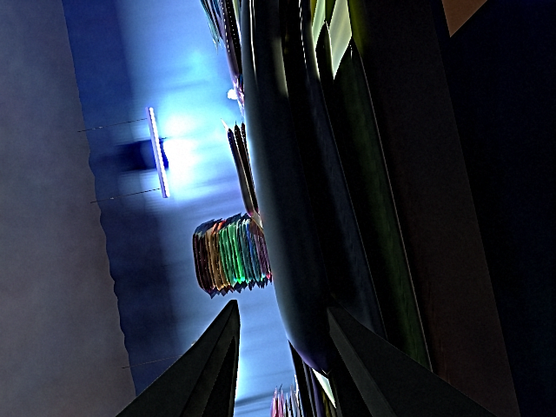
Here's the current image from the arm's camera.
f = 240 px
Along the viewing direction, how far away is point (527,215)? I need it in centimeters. ~31.1 centimeters
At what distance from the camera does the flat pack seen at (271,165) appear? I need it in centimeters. ~9.7 centimeters
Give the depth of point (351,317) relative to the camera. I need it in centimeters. ~7.7 centimeters
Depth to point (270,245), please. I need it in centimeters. ~10.4 centimeters
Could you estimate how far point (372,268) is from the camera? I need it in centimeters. ~11.0 centimeters
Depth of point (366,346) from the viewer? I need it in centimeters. ~6.2 centimeters
